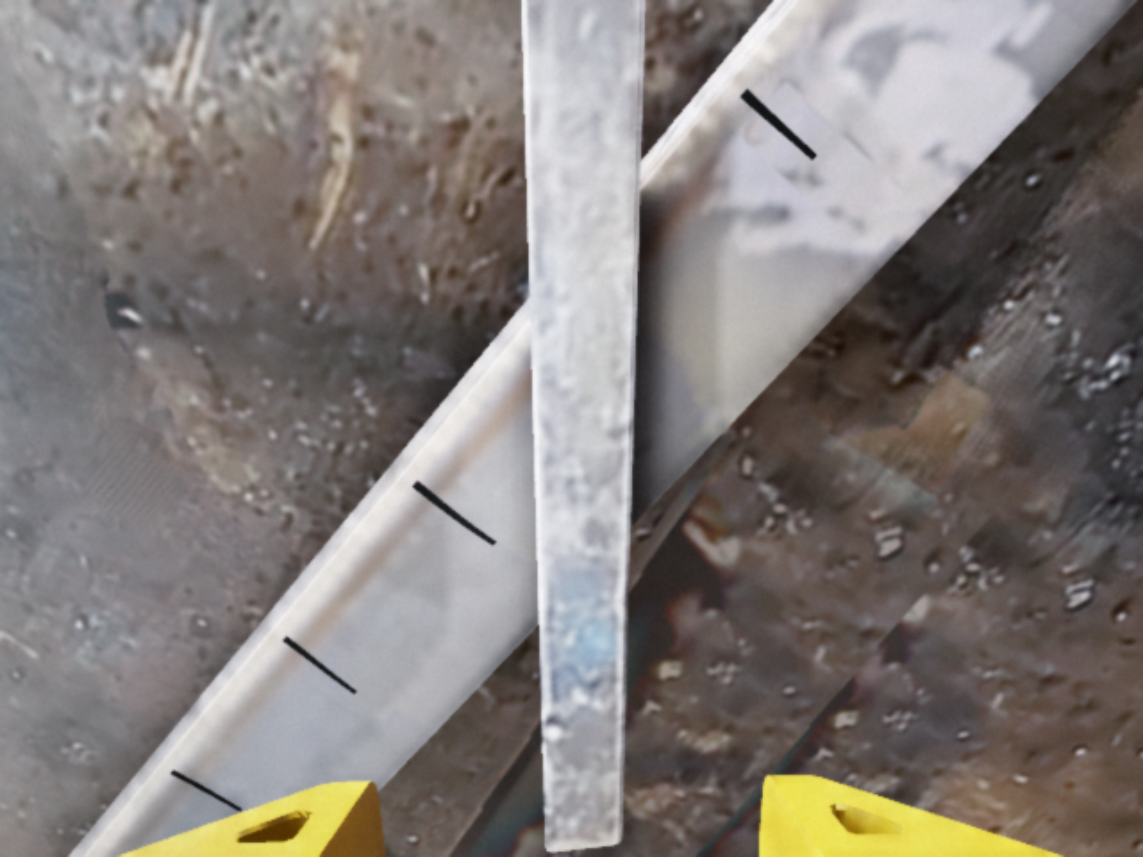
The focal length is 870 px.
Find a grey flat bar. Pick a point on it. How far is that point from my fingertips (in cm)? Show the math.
Where the fingertips would meet: at (566, 816), depth ~ 9.3 cm
Grey flat bar: at (586, 577), depth ~ 18.8 cm
Forward = object depth - fingertip depth = 18.8 - 9.3 = 9.5 cm
Right of the fingertips ~ 0.4 cm
Down from the fingertips ~ -0.9 cm
Straight-line distance = sqrt(forward**2 + right**2 + down**2) = sqrt(9.5**2 + 0.4**2 + (-0.9)**2) = 9.6 cm
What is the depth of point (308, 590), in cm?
20.2
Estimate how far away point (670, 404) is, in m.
0.183
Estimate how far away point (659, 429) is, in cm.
18.5
